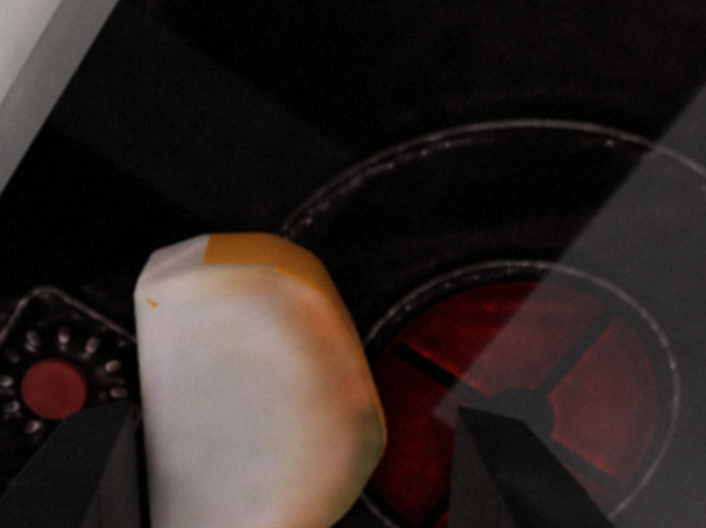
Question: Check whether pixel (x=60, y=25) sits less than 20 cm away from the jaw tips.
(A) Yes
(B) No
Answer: A

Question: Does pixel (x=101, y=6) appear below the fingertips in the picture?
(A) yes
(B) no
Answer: B

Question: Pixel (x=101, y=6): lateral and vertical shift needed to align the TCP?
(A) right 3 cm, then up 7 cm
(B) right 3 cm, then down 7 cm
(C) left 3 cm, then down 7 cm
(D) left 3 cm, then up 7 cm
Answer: D

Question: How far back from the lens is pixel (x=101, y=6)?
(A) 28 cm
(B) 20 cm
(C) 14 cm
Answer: C

